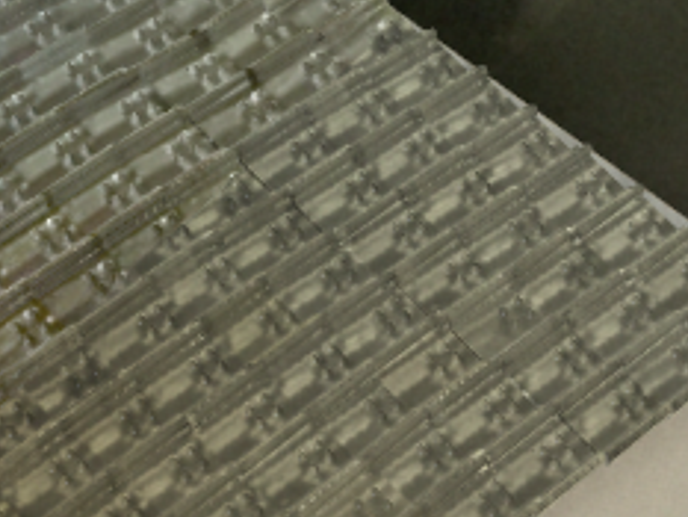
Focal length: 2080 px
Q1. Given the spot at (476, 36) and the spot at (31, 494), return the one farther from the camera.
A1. The spot at (476, 36)

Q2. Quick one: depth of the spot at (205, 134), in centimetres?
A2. 39.5 cm

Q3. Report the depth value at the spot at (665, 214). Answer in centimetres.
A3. 39.4 cm

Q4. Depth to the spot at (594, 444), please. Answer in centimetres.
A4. 36.5 cm

